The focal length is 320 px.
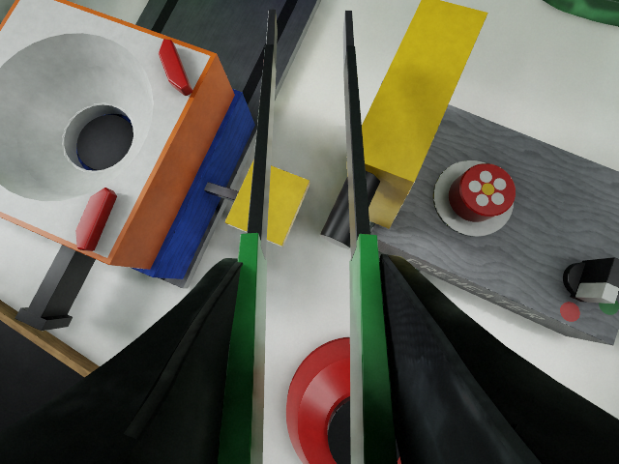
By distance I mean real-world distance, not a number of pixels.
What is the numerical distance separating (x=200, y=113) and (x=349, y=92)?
0.126 metres

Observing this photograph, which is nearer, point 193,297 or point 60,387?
point 193,297

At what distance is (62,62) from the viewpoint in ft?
0.684

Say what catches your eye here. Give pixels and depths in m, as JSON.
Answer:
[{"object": "small red block", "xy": [92, 213], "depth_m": 0.169}, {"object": "red flower cylinder", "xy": [474, 188], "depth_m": 0.210}]

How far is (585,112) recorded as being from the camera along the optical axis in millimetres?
284

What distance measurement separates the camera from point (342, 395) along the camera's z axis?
0.209 meters

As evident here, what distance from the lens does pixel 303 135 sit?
0.289 m

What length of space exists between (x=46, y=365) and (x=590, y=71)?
0.521 metres

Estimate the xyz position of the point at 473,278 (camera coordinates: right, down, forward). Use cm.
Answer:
(11.3, 3.2, 22.1)

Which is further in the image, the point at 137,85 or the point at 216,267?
the point at 137,85

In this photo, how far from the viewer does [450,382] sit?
0.045 m

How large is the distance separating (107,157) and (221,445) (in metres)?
0.224

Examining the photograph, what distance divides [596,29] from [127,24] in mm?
394

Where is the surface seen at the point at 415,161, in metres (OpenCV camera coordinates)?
(0.046, -0.031, 0.141)

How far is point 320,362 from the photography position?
0.231 meters

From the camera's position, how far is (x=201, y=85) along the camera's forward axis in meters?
0.189

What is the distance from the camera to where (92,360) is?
26.1cm

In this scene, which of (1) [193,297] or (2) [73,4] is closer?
(1) [193,297]
